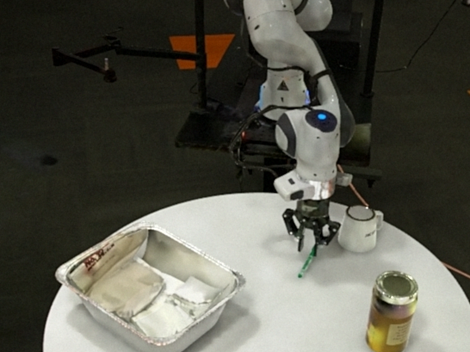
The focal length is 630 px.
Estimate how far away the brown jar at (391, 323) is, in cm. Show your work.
Actual span ≈ 8.5 cm
Edge pixels: (367, 319), (410, 327)
Apparent span = √((410 - 367)² + (327 - 319)²) = 44 px
Depth = focal length × actual span / apparent span = 630 × 8.5 / 44 = 121.7 cm
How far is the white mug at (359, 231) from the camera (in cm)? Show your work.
Actual span ≈ 11.8 cm
Edge pixels: (354, 252), (366, 205)
Apparent span = √((366 - 354)² + (252 - 205)²) = 49 px
Depth = focal length × actual span / apparent span = 630 × 11.8 / 49 = 151.7 cm
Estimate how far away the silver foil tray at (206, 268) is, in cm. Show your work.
Actual span ≈ 24.9 cm
Edge pixels: (112, 332), (180, 237)
Apparent span = √((180 - 112)² + (332 - 237)²) = 117 px
Depth = focal length × actual span / apparent span = 630 × 24.9 / 117 = 134.1 cm
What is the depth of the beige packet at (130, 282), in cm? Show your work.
Actual span ≈ 16.1 cm
Edge pixels: (102, 247), (148, 305)
Apparent span = √((148 - 102)² + (305 - 247)²) = 74 px
Depth = focal length × actual span / apparent span = 630 × 16.1 / 74 = 137.1 cm
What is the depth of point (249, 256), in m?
1.518
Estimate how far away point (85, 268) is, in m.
1.303
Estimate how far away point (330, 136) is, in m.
1.292
